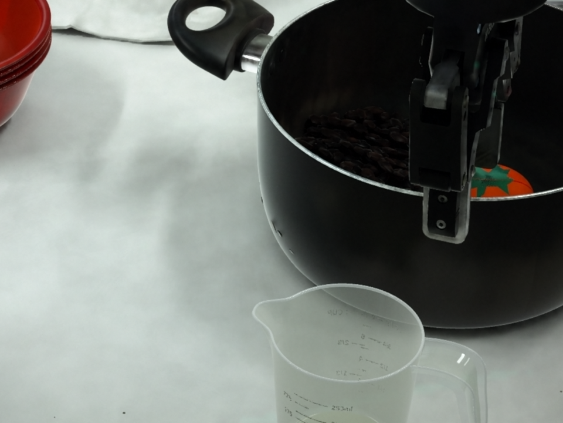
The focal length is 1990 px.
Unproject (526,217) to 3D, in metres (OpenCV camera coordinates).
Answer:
(0.140, 0.003, 1.132)

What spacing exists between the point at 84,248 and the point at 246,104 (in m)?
0.20

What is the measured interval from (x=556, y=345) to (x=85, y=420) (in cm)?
28.4

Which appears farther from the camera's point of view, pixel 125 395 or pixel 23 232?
pixel 23 232

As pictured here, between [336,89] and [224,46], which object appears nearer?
[224,46]

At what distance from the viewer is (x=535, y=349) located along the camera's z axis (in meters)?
1.18

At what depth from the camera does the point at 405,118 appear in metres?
1.36

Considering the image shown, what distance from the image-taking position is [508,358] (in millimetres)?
1174

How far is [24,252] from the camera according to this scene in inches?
48.95

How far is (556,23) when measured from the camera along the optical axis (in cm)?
130.0

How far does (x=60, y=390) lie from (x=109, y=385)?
2.8 centimetres

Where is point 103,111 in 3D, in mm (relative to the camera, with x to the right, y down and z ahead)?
(-123, -69, 1375)

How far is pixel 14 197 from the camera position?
50.81 inches

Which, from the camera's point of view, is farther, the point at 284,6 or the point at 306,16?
the point at 284,6

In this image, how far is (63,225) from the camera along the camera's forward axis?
4.156 ft

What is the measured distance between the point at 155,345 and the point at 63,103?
27.0 centimetres

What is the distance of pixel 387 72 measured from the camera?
1347 millimetres
